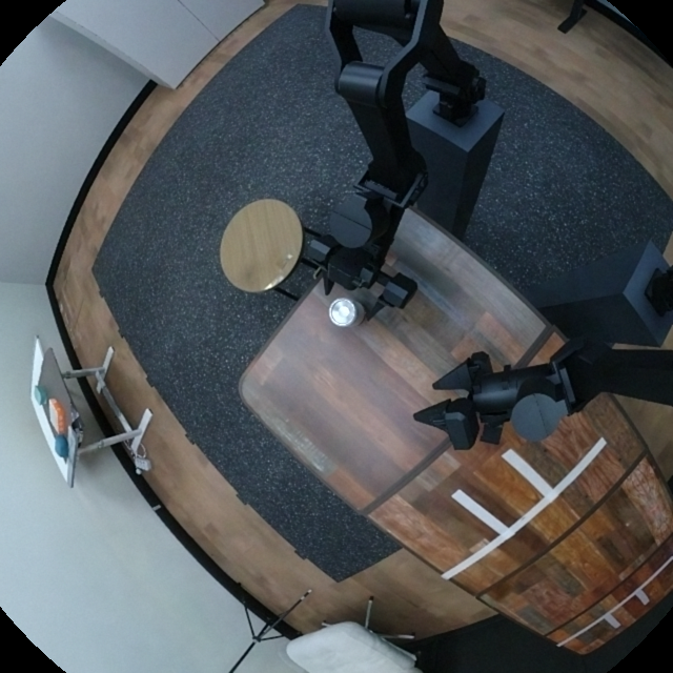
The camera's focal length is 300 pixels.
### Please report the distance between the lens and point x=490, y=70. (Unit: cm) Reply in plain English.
Point x=490, y=70 has a depth from the camera of 104.2 centimetres.

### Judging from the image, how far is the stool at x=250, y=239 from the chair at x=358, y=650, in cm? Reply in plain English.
The actual distance between the stool at x=250, y=239 and the chair at x=358, y=650 is close to 198.5 centimetres.

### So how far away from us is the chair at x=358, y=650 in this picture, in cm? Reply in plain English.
The estimated depth of the chair at x=358, y=650 from the camera is 90.5 centimetres.

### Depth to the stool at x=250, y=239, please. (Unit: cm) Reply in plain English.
Looking through the camera, the stool at x=250, y=239 is about 97.0 centimetres away.

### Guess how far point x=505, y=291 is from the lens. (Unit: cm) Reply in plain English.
Along the camera's viewing axis, point x=505, y=291 is 52.5 centimetres out.

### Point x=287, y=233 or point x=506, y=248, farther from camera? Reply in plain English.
When point x=287, y=233 and point x=506, y=248 are compared by camera distance, the farther is point x=506, y=248.

